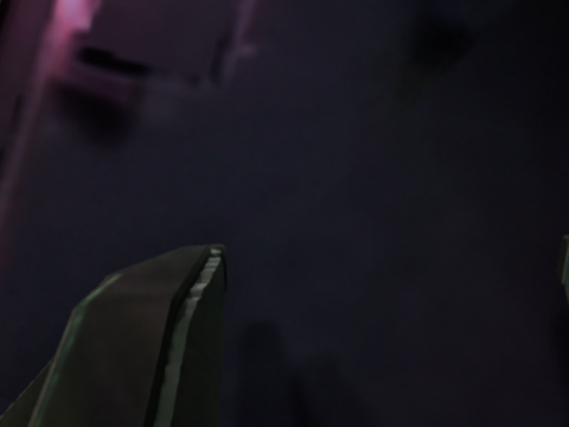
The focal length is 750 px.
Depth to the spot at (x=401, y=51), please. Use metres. 0.106 m
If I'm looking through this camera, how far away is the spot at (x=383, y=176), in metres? 0.106 m
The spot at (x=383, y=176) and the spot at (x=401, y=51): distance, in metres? 0.018 m
